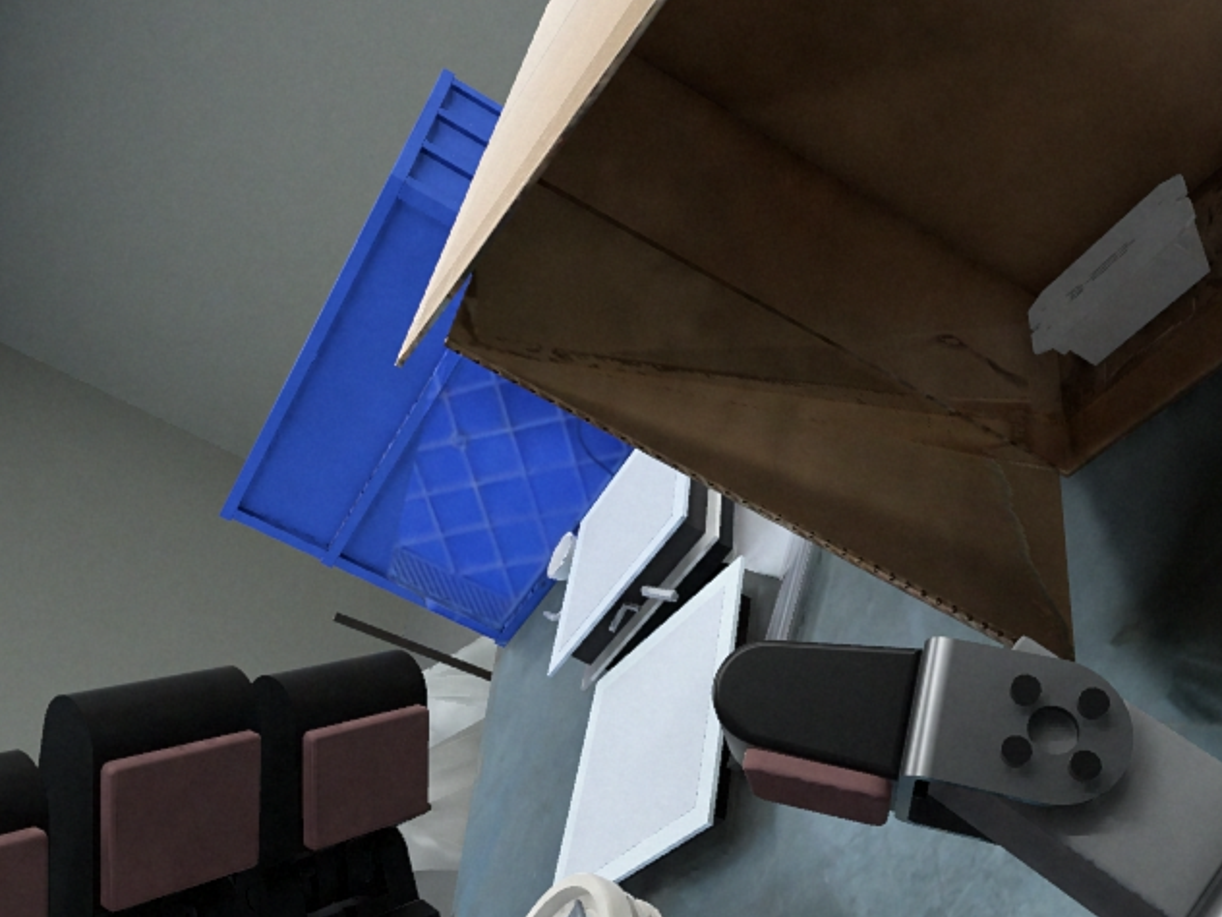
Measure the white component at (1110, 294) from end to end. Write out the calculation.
Physical size ≈ 7.5 cm
Edges: (1050, 349), (1194, 218)
Size in pixels = √((1194 − 1050)² + (349 − 218)²) = 195 px
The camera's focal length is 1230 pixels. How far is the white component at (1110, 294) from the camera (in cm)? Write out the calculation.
Depth = focal length × physical size ÷ size in pixels = 1230 × 7.5 ÷ 195 = 47.3 cm
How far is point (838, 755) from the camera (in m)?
0.17
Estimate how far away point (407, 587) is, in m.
1.18
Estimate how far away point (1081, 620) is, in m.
0.47
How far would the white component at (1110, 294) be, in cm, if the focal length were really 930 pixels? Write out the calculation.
Depth = focal length × physical size ÷ size in pixels = 930 × 7.5 ÷ 195 = 35.8 cm
